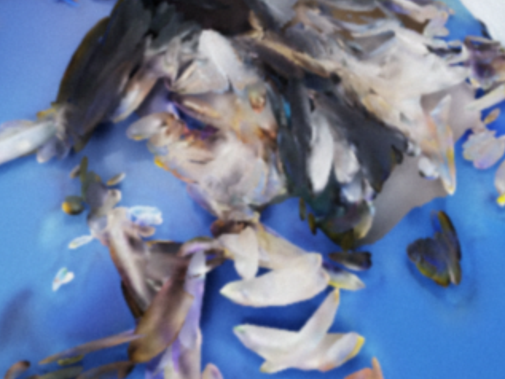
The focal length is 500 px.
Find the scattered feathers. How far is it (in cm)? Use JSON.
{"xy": [389, 110], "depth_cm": 25.9}
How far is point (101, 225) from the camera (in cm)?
20.9
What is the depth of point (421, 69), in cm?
26.6
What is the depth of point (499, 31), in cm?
32.4
